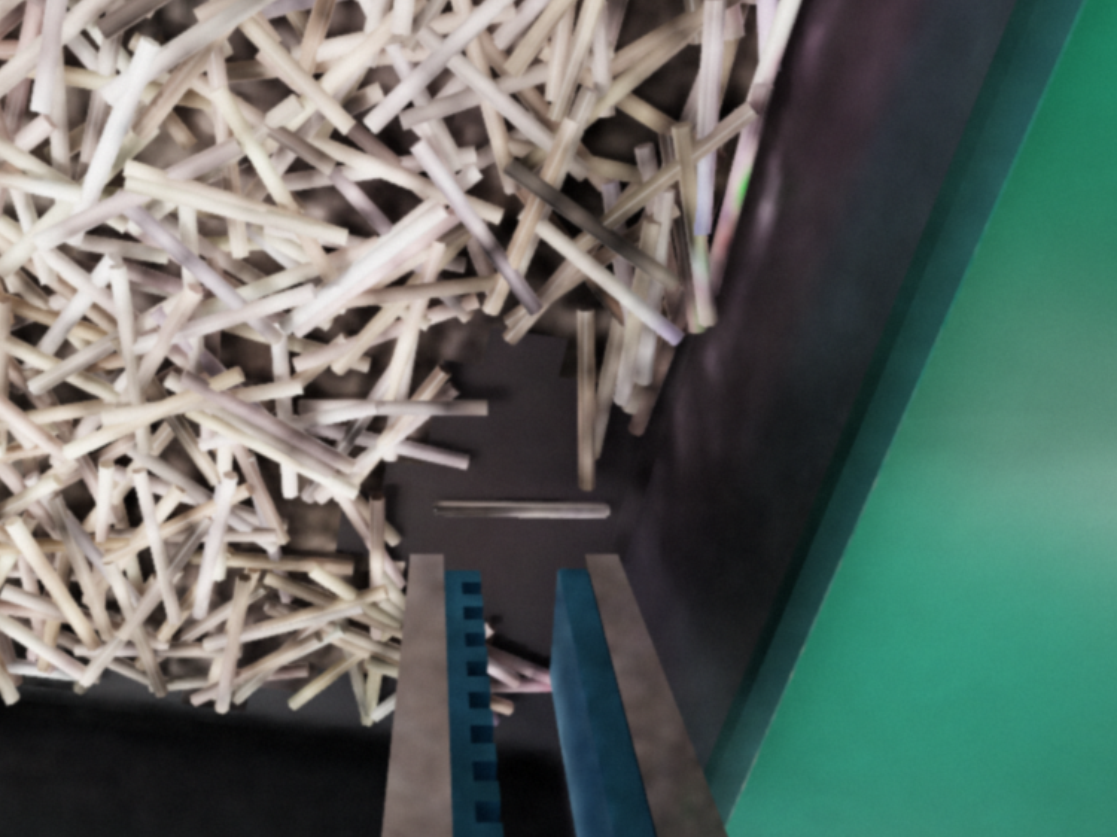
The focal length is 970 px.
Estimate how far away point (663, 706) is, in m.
0.084
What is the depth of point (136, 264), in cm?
12.0
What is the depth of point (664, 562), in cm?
12.6
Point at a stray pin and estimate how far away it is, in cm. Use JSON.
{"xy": [504, 508], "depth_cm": 13.6}
